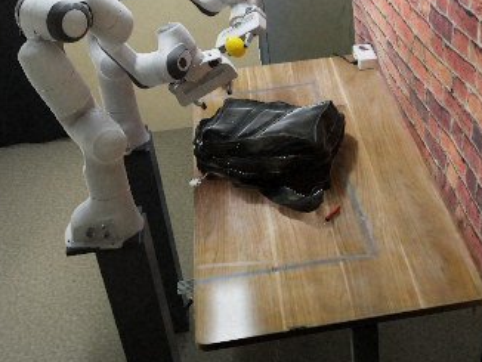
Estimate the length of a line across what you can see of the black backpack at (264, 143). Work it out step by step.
Actual size ≈ 50.0 cm
Edge pixels: (193, 140), (341, 148)
Apparent size = sqrt((341 - 193)^2 + (148 - 140)^2) = 148 px
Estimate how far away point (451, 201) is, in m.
2.19
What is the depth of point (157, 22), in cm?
406.1
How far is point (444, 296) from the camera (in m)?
1.87
